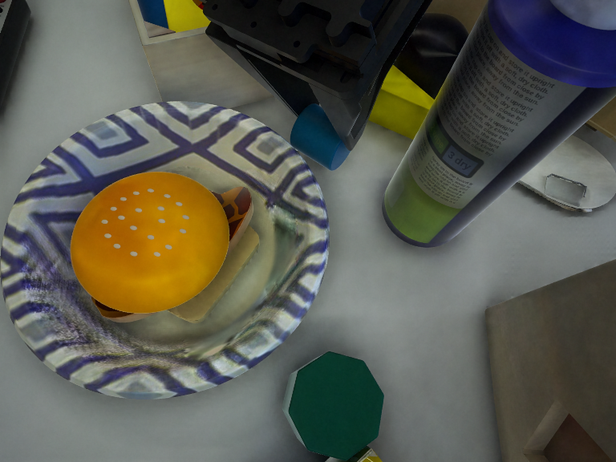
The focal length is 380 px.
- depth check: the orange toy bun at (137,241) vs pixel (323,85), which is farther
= orange toy bun at (137,241)
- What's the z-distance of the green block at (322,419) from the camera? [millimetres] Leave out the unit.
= 153
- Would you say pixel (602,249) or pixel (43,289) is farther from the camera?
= pixel (602,249)
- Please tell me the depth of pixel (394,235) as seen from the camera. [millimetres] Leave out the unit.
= 232
